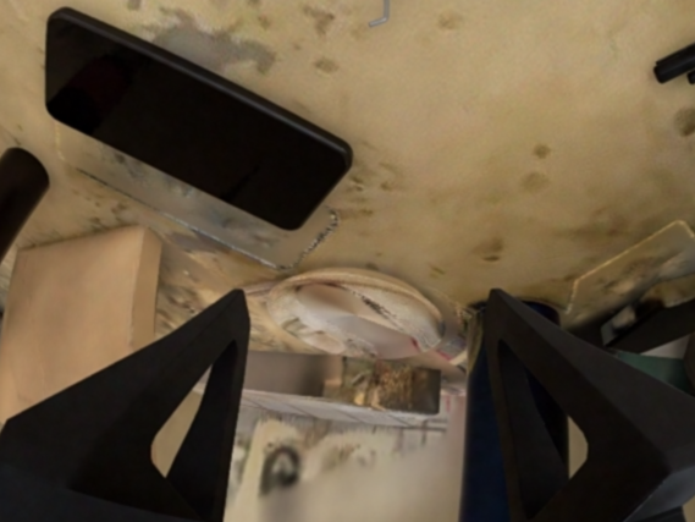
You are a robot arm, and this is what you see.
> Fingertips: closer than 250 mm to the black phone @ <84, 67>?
Yes
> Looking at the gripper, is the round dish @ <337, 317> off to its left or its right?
left
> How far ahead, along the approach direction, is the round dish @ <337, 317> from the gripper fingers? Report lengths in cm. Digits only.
16.2
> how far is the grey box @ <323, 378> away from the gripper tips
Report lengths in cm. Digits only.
31.0
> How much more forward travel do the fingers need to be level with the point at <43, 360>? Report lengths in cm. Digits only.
8.3
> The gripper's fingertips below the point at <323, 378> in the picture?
No
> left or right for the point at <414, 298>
right
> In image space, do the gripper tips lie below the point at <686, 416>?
No
